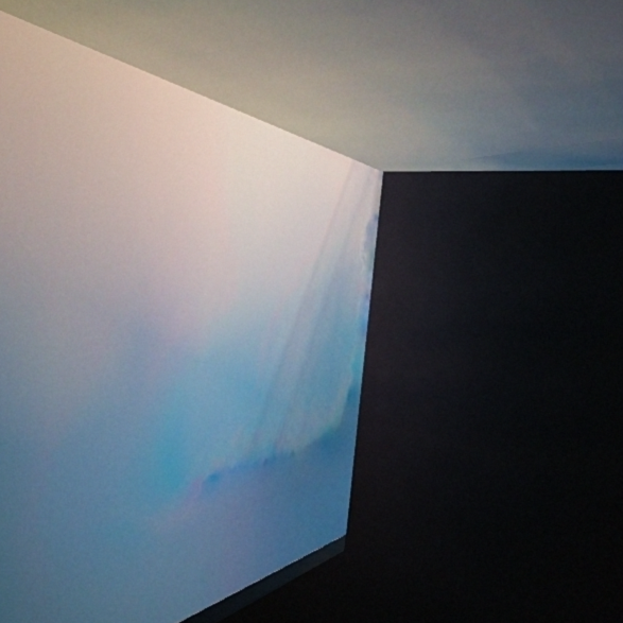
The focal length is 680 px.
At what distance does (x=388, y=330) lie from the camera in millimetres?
222

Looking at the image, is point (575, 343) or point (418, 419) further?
point (418, 419)

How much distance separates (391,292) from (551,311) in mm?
52

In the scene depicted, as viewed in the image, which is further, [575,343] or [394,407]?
[394,407]

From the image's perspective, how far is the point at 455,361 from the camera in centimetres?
21.0

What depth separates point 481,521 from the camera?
20.4 centimetres

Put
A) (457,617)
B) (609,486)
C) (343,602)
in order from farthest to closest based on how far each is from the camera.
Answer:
1. (343,602)
2. (457,617)
3. (609,486)

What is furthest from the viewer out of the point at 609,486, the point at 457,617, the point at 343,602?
the point at 343,602

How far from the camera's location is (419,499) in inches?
8.48

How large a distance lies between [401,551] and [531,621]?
0.044m

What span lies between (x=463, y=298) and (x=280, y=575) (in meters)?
0.100

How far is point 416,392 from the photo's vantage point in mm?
217

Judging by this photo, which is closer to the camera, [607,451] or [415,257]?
[607,451]

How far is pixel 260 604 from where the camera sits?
9.81 inches

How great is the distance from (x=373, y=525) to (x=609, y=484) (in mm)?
77

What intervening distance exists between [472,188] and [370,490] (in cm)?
10.4

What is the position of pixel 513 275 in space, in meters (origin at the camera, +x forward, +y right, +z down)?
(0.200, 0.060, -0.011)

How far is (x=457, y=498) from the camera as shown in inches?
8.21

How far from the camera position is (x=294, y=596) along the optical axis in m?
0.241

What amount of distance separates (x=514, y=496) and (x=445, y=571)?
34mm

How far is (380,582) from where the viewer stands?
0.730ft

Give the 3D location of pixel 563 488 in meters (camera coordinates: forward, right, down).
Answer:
(0.191, 0.072, 0.051)

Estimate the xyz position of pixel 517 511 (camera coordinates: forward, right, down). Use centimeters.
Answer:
(19.8, 6.1, 5.9)
